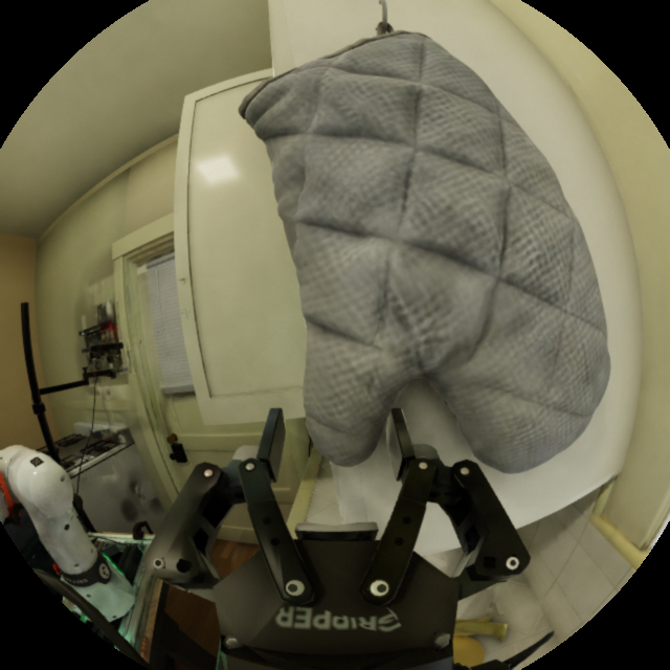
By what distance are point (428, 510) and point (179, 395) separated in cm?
151.9

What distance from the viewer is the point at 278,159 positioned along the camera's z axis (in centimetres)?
11.1

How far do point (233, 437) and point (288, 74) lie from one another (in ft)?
4.88

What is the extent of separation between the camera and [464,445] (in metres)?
0.16

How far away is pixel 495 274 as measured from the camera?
3.94 inches

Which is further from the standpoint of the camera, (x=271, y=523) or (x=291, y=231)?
(x=291, y=231)

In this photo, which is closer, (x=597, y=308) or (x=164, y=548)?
(x=164, y=548)

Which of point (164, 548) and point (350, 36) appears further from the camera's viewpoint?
point (350, 36)

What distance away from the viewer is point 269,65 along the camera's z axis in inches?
30.13

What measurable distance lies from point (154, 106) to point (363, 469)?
5.668 feet

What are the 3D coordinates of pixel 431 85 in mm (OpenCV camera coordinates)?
(51, -132, 88)

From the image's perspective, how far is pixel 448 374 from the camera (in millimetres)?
113

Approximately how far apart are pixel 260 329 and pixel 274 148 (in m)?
0.50

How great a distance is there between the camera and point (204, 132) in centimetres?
55.2

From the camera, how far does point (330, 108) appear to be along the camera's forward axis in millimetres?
95

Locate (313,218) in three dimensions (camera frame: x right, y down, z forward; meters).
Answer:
(-0.010, -0.054, 0.114)

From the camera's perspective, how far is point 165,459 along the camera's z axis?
125.7 cm
